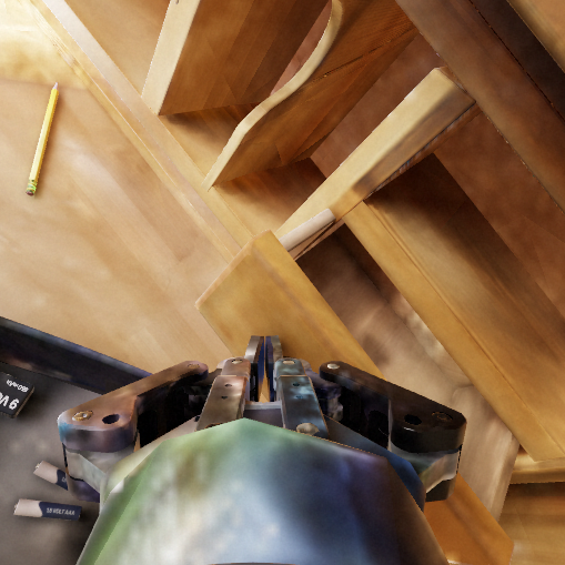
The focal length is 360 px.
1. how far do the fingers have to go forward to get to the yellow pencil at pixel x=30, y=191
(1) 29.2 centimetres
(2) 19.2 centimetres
(2) 19.2 centimetres
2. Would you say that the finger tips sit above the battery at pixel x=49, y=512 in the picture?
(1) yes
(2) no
(1) yes
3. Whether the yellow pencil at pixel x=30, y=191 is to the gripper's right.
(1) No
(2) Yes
(1) No
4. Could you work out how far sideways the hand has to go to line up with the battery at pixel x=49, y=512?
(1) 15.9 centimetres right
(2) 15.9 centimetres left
(2) 15.9 centimetres left
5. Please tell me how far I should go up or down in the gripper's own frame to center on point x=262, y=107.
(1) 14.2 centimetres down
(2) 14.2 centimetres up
(2) 14.2 centimetres up
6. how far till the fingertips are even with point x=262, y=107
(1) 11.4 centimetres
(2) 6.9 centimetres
(2) 6.9 centimetres
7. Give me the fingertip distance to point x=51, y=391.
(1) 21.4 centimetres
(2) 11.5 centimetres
(1) 21.4 centimetres
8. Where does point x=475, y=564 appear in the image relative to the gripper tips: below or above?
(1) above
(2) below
(2) below
